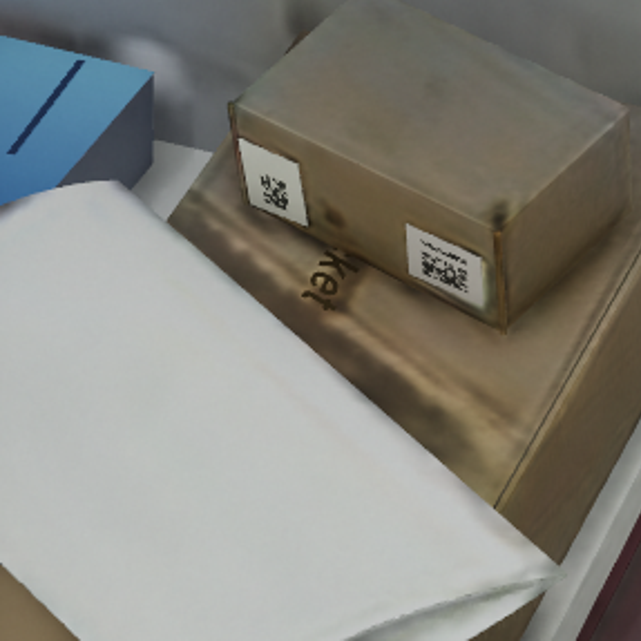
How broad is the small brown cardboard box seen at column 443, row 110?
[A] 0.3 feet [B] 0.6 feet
A
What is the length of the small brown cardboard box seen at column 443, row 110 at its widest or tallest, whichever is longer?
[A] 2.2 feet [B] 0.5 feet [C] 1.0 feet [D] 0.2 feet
B
